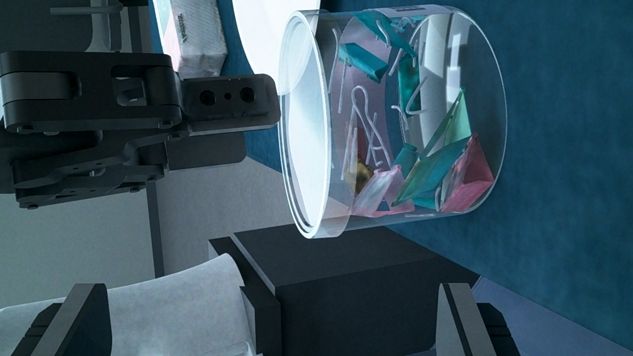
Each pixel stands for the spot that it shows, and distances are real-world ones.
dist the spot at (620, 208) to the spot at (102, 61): 18.5 cm
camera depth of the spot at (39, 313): 18.2 cm
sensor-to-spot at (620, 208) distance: 26.0 cm
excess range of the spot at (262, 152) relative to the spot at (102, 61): 40.0 cm
